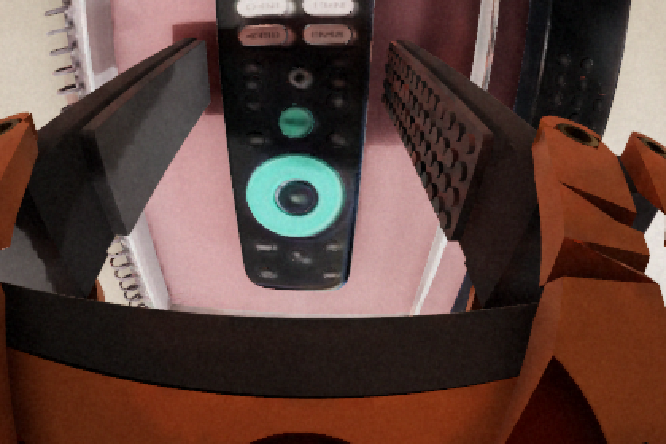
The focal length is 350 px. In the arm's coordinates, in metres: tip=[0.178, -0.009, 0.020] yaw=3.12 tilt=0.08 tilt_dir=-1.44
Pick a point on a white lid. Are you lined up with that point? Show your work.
White lid: pixel (97, 3)
Spot straight below the gripper: (296, 61)
Offset right in the image ≈ -0.068 m
Offset up in the image ≈ 0.027 m
Image right, in the arm's axes = (cos(yaw), sin(yaw)) = (cos(3.12), sin(3.12)) = (-1.000, 0.022)
Image up, in the arm's axes = (-sin(yaw), cos(yaw)) = (-0.022, -1.000)
Move = offset right × image right + offset up × image up = -0.068 × (-1.000, 0.022) + 0.027 × (-0.022, -1.000) = (0.067, -0.028) m
Target = tip + move = (0.178, -0.009) + (0.067, -0.028) = (0.245, -0.037) m
Distance to move = √(0.067² + (-0.028)²) = 0.073 m
Lined up (within 0.02 m)? 0.073 ≥ 0.02, so no
